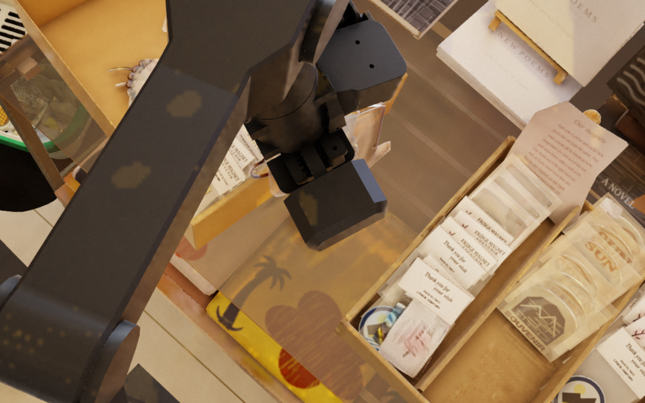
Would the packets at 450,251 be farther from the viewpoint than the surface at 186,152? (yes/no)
yes
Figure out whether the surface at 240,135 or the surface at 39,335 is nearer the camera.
the surface at 39,335
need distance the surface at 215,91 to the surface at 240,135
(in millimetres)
approx. 425 mm
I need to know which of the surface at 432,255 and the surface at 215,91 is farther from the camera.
the surface at 432,255
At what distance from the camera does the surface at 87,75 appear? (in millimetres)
approx. 774 mm
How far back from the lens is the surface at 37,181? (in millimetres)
approx. 1152 mm
